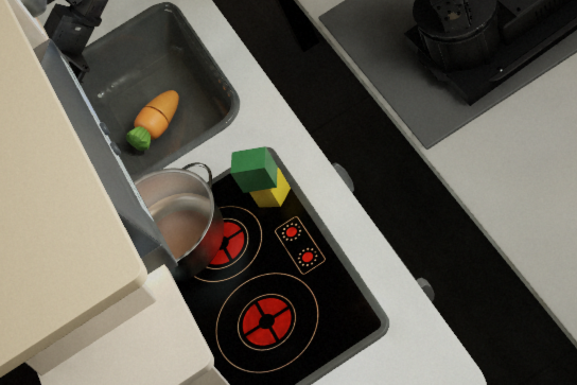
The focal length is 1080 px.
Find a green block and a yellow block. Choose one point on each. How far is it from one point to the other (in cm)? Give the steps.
Green block: pixel (256, 176), depth ≈ 109.9 cm
Yellow block: pixel (261, 198), depth ≈ 114.2 cm
Difference in the image plane ≈ 2.5 cm
Depth difference = 114.2 − 109.9 = 4.3 cm
Total distance = √(difference in the image plane² + depth difference²) = √(2.5² + 4.3²) = 5.0 cm
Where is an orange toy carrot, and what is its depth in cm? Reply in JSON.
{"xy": [167, 103], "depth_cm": 133.0}
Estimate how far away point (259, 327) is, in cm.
107.5
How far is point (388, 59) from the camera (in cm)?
138.7
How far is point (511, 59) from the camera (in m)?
1.302
